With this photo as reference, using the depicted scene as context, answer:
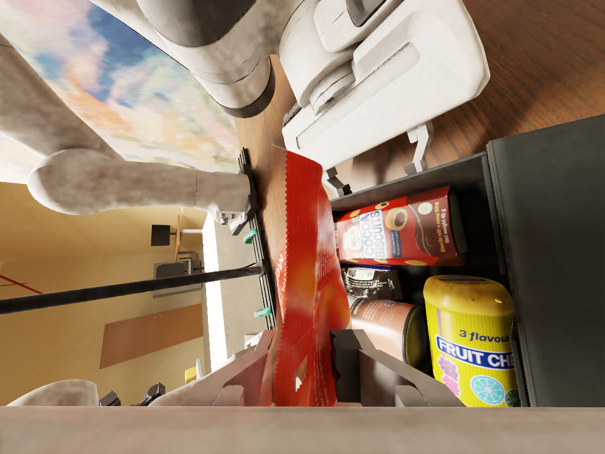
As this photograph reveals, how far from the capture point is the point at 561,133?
9.7 centimetres

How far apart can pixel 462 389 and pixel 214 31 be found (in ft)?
1.099

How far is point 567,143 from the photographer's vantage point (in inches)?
3.76

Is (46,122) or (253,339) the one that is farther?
(253,339)

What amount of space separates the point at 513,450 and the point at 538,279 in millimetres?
124

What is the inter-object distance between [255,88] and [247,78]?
0.025m

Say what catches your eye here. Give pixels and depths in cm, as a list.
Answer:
- red biscuit box [379, 240]: 20.5 cm
- small black wrapped snack [390, 289]: 19.7 cm

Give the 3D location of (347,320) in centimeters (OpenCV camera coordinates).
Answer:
(2.6, 5.4, 10.2)

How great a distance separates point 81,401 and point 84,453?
1.391ft

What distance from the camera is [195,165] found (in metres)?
1.138

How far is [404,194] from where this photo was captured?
8.07 inches

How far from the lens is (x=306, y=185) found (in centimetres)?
4.2

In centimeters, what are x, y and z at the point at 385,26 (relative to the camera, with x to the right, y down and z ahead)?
(5.7, -13.7, 12.1)

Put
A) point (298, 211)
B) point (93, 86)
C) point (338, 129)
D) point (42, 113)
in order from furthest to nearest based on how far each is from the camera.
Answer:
point (93, 86)
point (42, 113)
point (338, 129)
point (298, 211)

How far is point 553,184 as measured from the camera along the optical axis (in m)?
0.097

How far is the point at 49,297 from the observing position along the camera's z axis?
0.931 feet

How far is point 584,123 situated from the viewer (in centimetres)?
9.3

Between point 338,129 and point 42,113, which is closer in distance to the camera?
point 338,129
